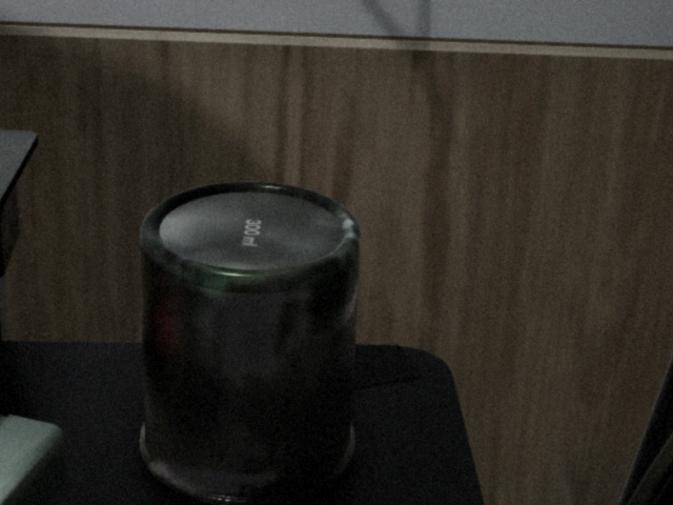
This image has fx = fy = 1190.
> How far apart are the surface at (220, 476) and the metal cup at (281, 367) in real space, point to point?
That's roughly 3.8cm.
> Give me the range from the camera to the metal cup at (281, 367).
Estimated at 30.5cm.
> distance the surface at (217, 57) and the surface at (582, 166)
It comes to 27.7cm.
